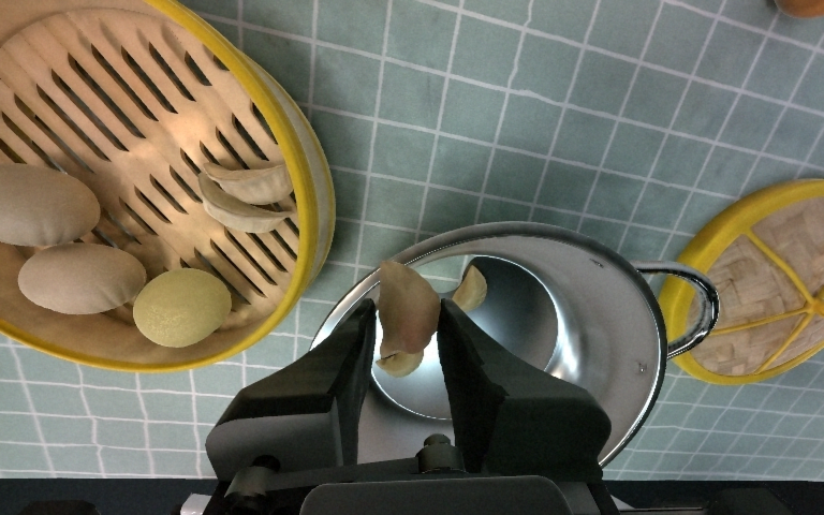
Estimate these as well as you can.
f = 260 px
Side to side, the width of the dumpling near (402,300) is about 3 centimeters.
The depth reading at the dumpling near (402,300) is 10 centimeters.
